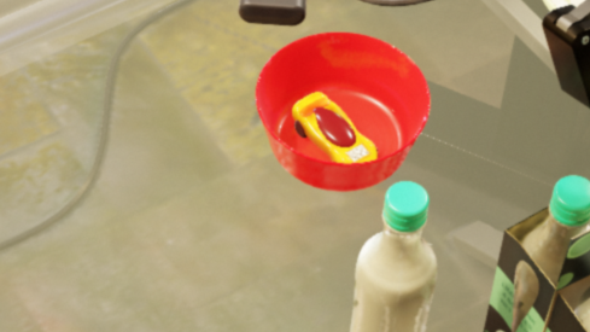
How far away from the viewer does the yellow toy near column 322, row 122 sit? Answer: 1.26 metres
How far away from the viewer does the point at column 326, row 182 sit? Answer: 1.24 metres
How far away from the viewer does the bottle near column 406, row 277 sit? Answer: 1.08 metres
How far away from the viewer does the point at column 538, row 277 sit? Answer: 1.08 metres
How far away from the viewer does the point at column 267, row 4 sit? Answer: 1.33 metres
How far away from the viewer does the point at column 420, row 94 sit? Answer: 1.26 metres
